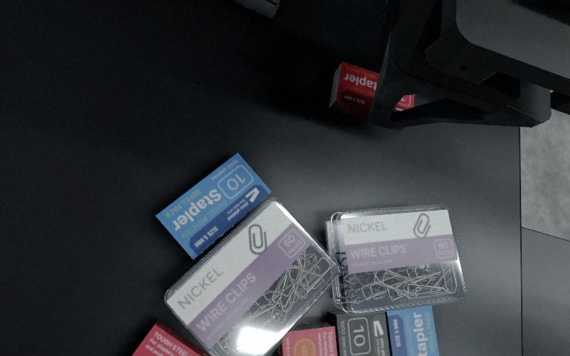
Euclidean the clear purple paper clip box @ (410, 253)–the surface at (443, 140) (centimetres) = 9.3
the surface at (194, 25) depth value (centimetres) = 19.9
the clear purple paper clip box @ (410, 253) depth value (centimetres) = 17.0
